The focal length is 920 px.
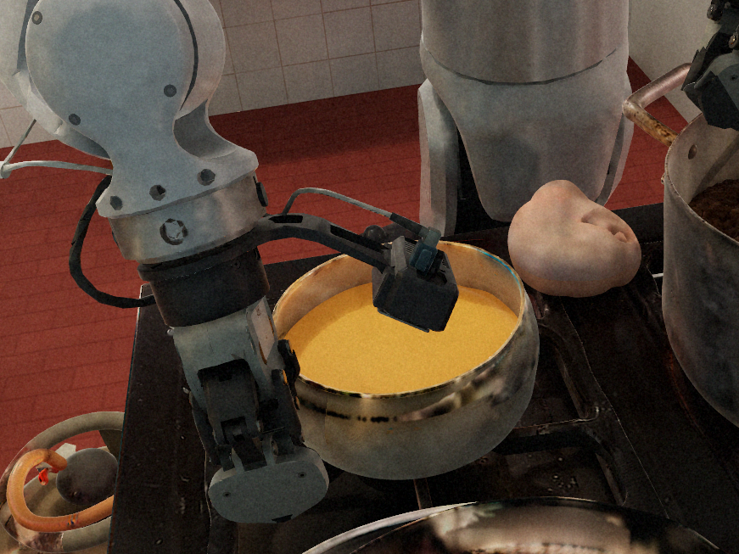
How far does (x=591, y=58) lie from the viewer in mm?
941

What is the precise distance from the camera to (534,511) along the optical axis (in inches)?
16.59

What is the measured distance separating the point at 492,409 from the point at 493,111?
0.452 m

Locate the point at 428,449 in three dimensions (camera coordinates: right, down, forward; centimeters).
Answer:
(3.8, 11.1, 59.0)

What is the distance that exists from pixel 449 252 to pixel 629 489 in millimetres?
219

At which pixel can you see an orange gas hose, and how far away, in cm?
(38, 523), 96.4 cm

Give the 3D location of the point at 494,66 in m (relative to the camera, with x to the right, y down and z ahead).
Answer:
(0.127, -0.215, 0.937)

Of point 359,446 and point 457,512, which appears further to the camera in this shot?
point 359,446

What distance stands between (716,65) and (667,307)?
0.715 feet

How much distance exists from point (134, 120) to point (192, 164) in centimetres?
3.3

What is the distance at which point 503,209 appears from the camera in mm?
1060

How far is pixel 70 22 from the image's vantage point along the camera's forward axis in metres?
0.381

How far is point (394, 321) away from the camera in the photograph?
71.1 cm

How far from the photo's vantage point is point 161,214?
42.1 centimetres

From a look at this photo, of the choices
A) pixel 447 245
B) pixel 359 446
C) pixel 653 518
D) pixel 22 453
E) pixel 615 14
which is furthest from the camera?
pixel 22 453

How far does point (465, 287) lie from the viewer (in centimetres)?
73.2

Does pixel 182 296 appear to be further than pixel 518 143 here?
No

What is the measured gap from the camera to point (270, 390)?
17.93 inches
